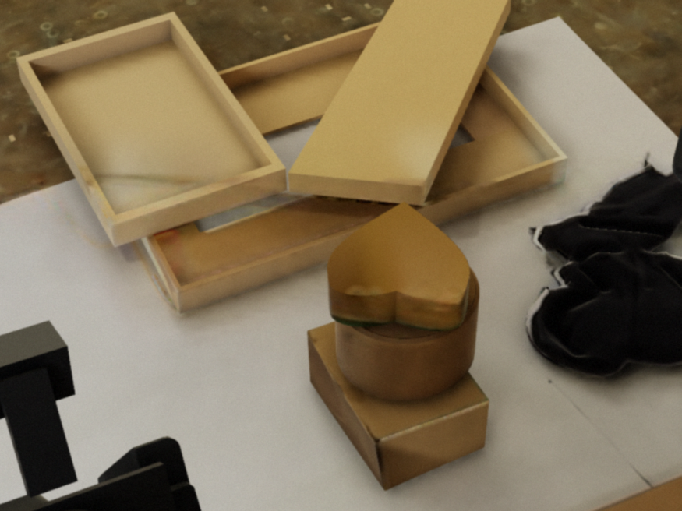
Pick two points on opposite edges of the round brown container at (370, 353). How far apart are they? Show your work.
Physical size ≈ 8.3 cm
Opposite edges: (344, 374), (477, 320)
Size in pixels = √((477 − 344)² + (374 − 320)²) = 144 px
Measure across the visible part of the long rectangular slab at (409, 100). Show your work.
Physical size ≈ 9.0 cm
Opposite edges: (349, 73), (459, 123)
Size in pixels = √((459 − 349)² + (123 − 73)²) = 121 px
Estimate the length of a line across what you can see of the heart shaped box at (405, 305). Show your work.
Physical size ≈ 7.6 cm
Opposite edges: (329, 309), (467, 302)
Size in pixels = √((467 − 329)² + (309 − 302)²) = 138 px
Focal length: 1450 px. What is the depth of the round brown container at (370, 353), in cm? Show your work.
Distance = focal length × physical size / size in pixels = 1450 × 8.3 / 144 = 83.6 cm
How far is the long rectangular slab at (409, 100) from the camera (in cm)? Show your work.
Distance = focal length × physical size / size in pixels = 1450 × 9.0 / 121 = 107.9 cm
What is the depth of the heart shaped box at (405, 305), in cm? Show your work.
Distance = focal length × physical size / size in pixels = 1450 × 7.6 / 138 = 79.9 cm
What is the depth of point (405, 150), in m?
0.991
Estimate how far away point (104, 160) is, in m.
1.022
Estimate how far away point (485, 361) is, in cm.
91.4
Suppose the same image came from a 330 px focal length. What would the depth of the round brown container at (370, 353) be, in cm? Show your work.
Distance = focal length × physical size / size in pixels = 330 × 8.3 / 144 = 19.0 cm
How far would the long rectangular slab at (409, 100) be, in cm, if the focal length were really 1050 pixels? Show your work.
Distance = focal length × physical size / size in pixels = 1050 × 9.0 / 121 = 78.1 cm
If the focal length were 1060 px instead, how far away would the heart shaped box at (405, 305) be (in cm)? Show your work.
Distance = focal length × physical size / size in pixels = 1060 × 7.6 / 138 = 58.4 cm
